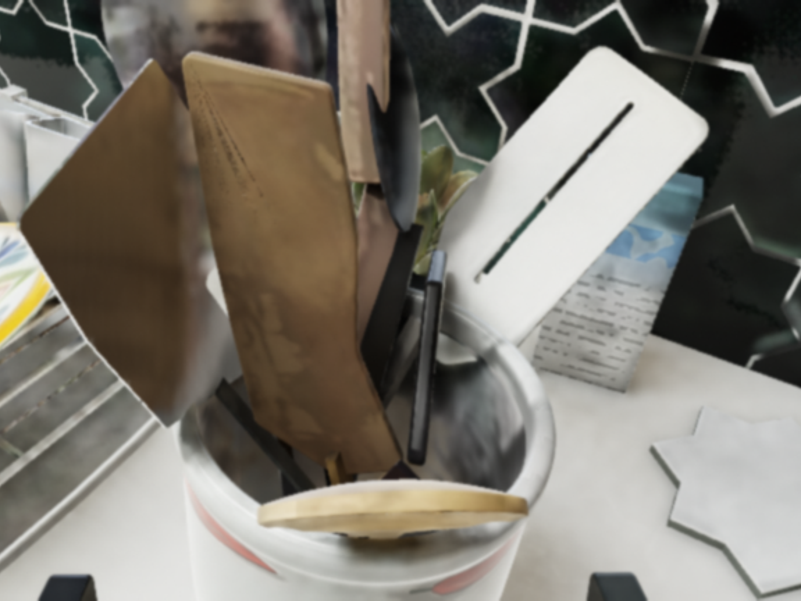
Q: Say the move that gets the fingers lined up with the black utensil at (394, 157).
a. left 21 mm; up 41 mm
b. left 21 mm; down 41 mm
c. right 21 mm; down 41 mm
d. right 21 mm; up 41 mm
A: d. right 21 mm; up 41 mm
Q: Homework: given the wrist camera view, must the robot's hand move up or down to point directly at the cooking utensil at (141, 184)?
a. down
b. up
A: b. up
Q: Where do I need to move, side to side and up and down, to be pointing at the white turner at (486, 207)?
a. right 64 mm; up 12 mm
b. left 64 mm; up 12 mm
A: a. right 64 mm; up 12 mm
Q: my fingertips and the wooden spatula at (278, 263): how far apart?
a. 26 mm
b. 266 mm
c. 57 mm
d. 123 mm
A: d. 123 mm
